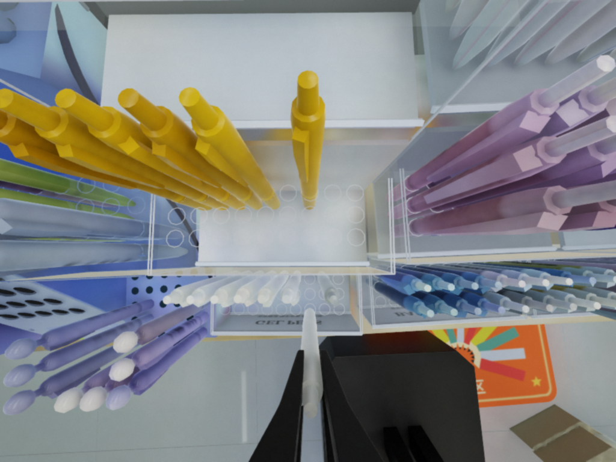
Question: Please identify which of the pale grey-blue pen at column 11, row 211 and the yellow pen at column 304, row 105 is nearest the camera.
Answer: the yellow pen

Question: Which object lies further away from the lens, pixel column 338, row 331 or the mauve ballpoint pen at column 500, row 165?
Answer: pixel column 338, row 331

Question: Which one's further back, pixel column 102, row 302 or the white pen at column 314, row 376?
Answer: pixel column 102, row 302

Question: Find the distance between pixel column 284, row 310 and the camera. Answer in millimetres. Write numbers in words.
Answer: two hundred sixty-nine millimetres

